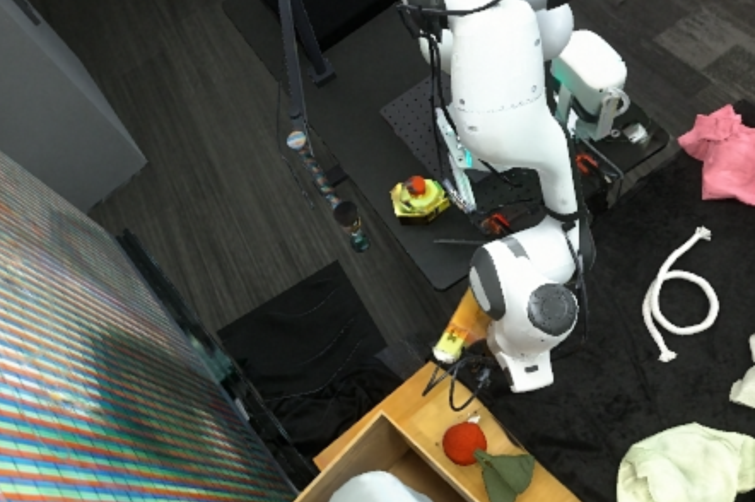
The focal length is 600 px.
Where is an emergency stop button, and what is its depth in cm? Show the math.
Location: (417, 193)
Endpoints: (396, 213), (444, 189)
Span in pixels = √((444 − 396)² + (213 − 189)²) = 54 px
Physical span ≈ 11.7 cm
Distance = focal length × physical span / span in pixels = 600 × 11.7 / 54 = 130.0 cm
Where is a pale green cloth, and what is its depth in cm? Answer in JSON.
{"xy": [689, 470], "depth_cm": 105.6}
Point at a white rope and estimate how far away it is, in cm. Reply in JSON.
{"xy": [709, 320], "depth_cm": 114.5}
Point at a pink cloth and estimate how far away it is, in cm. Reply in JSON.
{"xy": [731, 144], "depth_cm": 119.9}
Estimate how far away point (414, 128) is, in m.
1.468
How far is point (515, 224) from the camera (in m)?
1.325
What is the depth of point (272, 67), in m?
1.691
